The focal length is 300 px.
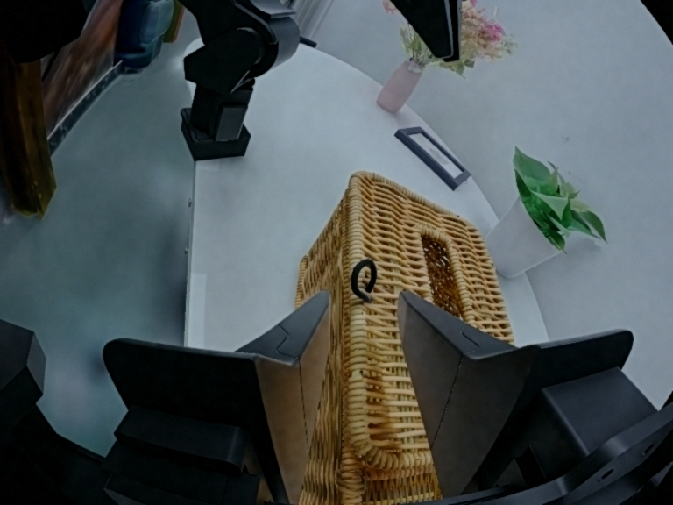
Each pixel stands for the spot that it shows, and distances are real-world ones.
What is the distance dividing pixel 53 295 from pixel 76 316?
12.3 cm

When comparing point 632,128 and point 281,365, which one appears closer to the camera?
point 281,365

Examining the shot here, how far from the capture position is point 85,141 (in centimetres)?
104.1

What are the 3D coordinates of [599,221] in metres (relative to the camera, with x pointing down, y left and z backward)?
(-0.047, -0.397, -0.329)

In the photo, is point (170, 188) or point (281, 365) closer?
point (281, 365)

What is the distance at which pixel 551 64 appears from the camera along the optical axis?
43.0 cm

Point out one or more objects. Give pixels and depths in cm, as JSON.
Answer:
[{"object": "pink vase", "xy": [387, 97], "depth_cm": 58.0}, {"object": "green plant", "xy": [509, 238], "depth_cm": 39.1}]

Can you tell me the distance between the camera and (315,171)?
35.3 cm

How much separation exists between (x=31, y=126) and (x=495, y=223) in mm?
1340

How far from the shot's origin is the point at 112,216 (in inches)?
37.00

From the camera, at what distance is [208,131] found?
10.14 inches

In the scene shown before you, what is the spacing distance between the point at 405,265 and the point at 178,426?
0.481 feet

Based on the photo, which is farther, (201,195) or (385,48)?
(385,48)

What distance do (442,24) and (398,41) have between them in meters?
1.125

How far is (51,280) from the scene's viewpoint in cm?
68.7

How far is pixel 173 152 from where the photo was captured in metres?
1.273

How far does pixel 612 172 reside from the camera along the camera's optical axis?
1.110 ft

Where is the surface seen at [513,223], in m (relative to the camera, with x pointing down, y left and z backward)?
(-0.043, -0.257, -0.385)
